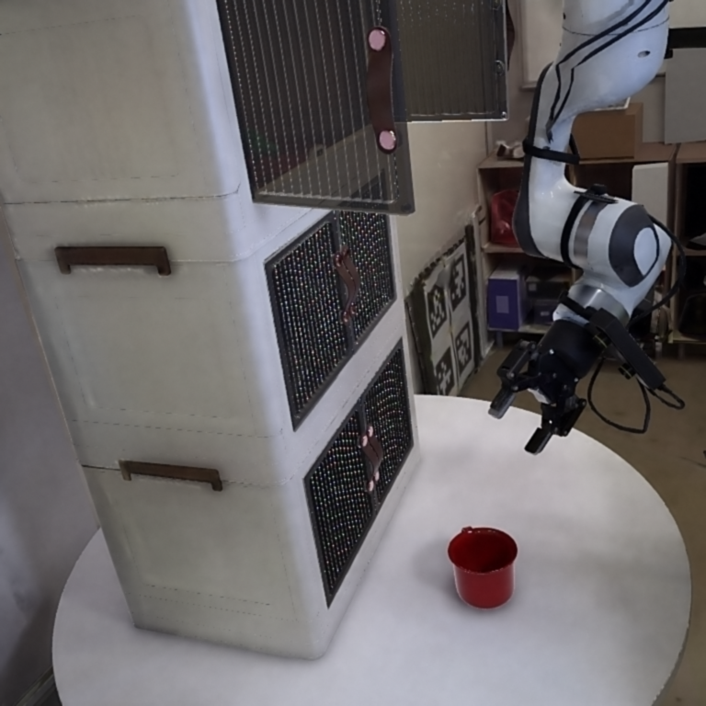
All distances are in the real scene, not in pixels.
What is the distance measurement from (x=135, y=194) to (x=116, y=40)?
13.9cm

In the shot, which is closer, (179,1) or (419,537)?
(179,1)

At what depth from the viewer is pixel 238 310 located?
30.49 inches

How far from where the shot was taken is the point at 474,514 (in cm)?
120.0

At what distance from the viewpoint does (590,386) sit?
3.435 feet

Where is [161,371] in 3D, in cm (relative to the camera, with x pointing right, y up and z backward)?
(-20.9, -2.1, -84.5)

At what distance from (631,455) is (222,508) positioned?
6.345ft

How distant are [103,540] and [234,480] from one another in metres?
0.50

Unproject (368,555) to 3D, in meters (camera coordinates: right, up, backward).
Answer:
(0.022, -0.293, -1.120)

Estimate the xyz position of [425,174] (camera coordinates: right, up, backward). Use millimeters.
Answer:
(237, 587, -2544)

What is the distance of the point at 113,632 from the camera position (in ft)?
3.51

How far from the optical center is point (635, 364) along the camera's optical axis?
953mm

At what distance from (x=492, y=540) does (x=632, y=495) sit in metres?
0.28

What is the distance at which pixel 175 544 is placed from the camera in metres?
0.96

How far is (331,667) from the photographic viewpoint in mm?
965

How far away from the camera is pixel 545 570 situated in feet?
3.51

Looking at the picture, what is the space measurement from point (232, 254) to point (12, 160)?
253 mm

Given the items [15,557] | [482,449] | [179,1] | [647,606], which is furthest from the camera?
[482,449]

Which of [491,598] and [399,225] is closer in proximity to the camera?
[491,598]

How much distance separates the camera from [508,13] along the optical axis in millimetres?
946

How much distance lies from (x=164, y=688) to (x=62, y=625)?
218mm

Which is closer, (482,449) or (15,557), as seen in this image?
(15,557)

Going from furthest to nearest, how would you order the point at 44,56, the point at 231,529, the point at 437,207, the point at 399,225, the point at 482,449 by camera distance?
the point at 437,207 → the point at 399,225 → the point at 482,449 → the point at 231,529 → the point at 44,56
